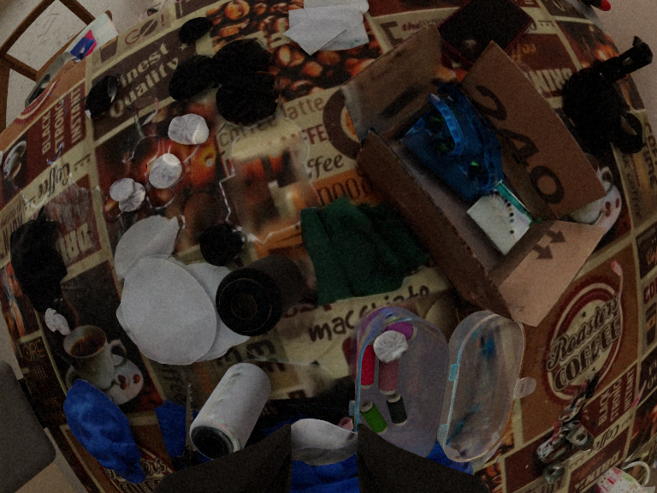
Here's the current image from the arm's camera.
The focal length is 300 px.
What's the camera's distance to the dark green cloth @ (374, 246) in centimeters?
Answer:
25.9
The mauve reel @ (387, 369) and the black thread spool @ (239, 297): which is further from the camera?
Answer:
mauve reel
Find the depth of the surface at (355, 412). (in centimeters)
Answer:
20.5
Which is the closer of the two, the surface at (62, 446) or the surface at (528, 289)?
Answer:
surface at (528, 289)
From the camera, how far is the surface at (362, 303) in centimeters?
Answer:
26.6
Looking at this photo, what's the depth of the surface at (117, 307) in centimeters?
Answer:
26.8
